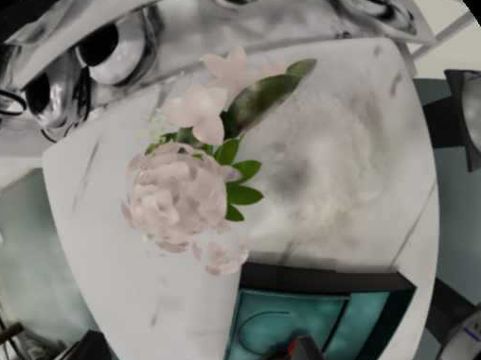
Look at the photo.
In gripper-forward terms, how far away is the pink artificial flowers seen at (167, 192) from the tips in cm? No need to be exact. 3 centimeters.
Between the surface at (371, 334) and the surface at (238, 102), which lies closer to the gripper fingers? The surface at (238, 102).
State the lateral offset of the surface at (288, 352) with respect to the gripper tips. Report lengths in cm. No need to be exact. 10 centimeters right.
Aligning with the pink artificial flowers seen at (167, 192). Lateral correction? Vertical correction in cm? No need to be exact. 2 centimeters left / 7 centimeters up.
